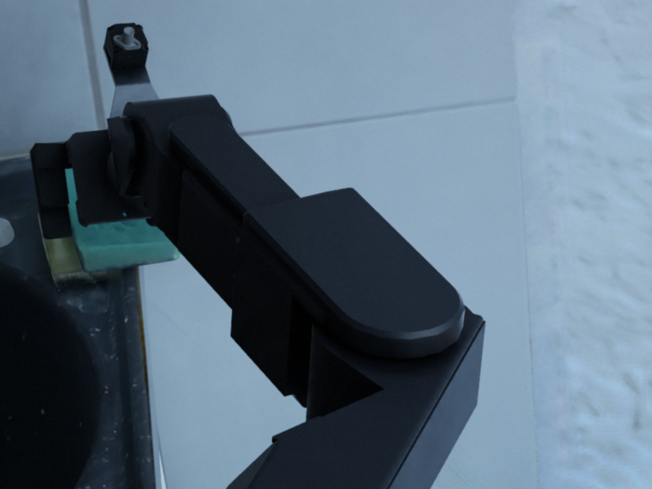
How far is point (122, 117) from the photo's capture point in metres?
2.17

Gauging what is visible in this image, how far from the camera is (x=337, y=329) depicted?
190.9 cm

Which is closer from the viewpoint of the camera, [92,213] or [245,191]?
[245,191]

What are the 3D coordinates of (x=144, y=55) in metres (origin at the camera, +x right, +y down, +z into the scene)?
(-0.127, -0.132, 2.275)

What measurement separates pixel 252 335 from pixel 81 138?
0.997 feet

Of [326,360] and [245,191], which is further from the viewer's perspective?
[245,191]

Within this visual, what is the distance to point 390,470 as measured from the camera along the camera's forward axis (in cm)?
180.7

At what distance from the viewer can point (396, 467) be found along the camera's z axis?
1.81m

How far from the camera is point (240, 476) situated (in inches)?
71.48

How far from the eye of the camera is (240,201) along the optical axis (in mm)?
2047

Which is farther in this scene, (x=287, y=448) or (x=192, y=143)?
(x=192, y=143)

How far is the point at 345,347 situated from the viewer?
190.9 centimetres

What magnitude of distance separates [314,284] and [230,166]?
0.592 feet

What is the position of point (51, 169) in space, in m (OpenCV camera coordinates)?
(-0.192, -0.052, 2.269)

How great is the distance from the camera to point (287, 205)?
6.574ft

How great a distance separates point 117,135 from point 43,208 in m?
0.11

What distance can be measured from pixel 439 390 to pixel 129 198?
43.1 centimetres
